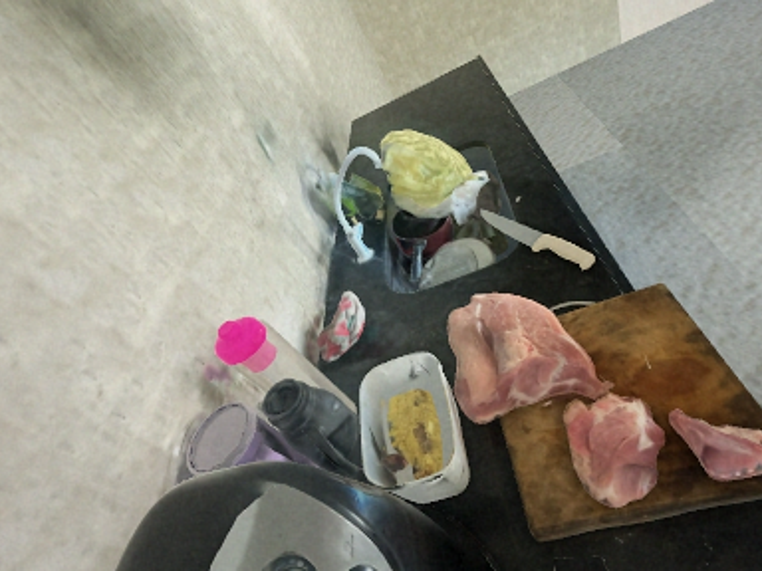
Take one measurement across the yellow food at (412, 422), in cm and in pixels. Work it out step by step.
Real size ≈ 10.5 cm
Edge pixels: (412, 391), (412, 465)
Size in the image = 465 - 391 = 74 px
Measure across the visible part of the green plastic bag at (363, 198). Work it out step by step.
Real size ≈ 11.5 cm
Edge pixels: (347, 182), (376, 211)
Size in the image = √((376 - 347)² + (211 - 182)²) = 41 px
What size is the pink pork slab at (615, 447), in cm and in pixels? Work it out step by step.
Real size ≈ 10.9 cm
Edge pixels: (573, 460), (664, 433)
Size in the image = √((664 - 573)² + (460 - 433)²) = 95 px
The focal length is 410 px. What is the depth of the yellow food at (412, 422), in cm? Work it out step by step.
Depth = focal length × real size / size in the image = 410 × 10.5 / 74 = 58.2 cm
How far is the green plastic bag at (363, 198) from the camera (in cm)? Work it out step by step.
Depth = focal length × real size / size in the image = 410 × 11.5 / 41 = 115.0 cm
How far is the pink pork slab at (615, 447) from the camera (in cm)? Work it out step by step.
Depth = focal length × real size / size in the image = 410 × 10.9 / 95 = 47.0 cm
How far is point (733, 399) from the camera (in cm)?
48.7
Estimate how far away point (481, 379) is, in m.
0.584
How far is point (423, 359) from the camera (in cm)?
62.2
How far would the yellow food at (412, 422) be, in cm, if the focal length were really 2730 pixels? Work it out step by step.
Depth = focal length × real size / size in the image = 2730 × 10.5 / 74 = 387.4 cm
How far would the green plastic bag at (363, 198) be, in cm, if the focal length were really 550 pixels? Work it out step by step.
Depth = focal length × real size / size in the image = 550 × 11.5 / 41 = 154.3 cm
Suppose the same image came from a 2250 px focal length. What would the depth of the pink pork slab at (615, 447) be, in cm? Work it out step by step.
Depth = focal length × real size / size in the image = 2250 × 10.9 / 95 = 258.2 cm
